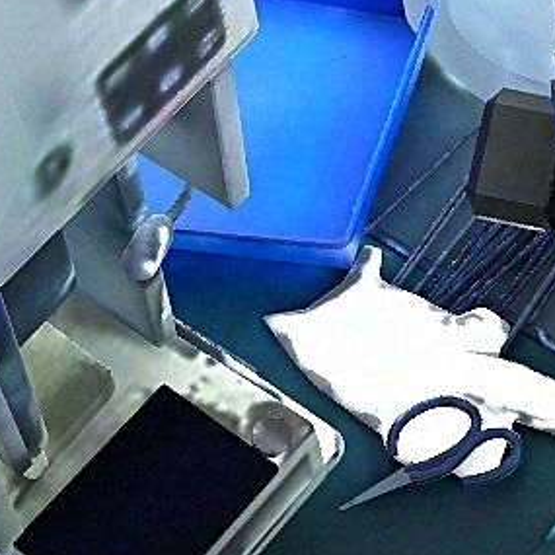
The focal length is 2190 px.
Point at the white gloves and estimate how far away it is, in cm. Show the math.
Pixel: (390, 337)
Endpoints: (376, 430), (480, 307)
Apparent size = √((480 - 376)² + (430 - 307)²) = 161 px
Actual size ≈ 8.5 cm
Distance from the camera = focal length · actual size / apparent size = 2190 · 8.5 / 161 = 115.6 cm
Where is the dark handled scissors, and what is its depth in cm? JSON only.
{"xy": [470, 439], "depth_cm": 107.0}
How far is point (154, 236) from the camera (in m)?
0.942
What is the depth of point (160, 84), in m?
0.754
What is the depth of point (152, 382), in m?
1.041
